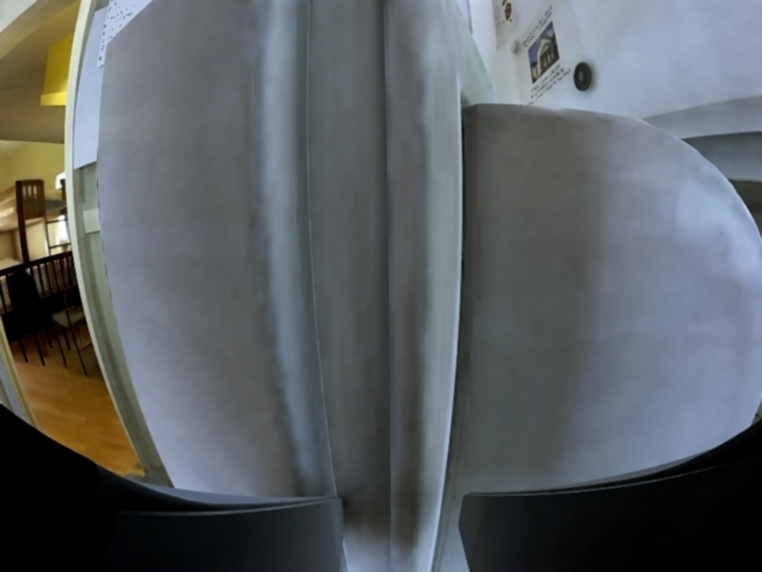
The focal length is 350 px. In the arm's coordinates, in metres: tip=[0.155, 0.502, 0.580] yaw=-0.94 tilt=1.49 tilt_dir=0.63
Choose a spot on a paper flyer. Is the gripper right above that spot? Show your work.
Paper flyer: at (560, 54)
Where the gripper would land: below the picture
Error right in the picture ≈ 0.191 m
Error up in the picture ≈ 0.277 m
Picture right, in the arm's axes = (cos(yaw), sin(yaw)) = (cos(-0.94), sin(-0.94)) = (0.590, -0.808)
Picture up, in the arm's axes = (-sin(yaw), cos(yaw)) = (0.808, 0.590)
Move = error right * picture right + error up * picture up = 0.191 * (0.590, -0.808) + 0.277 * (0.808, 0.590) = (0.337, 0.009) m
Target = tip + move = (0.155, 0.502) + (0.337, 0.009) = (0.492, 0.511) m
Distance to move = sqrt(0.337^2 + 0.009^2) = 0.337 m
Lined up (within 0.02 m)? 0.337 >= 0.02, so no
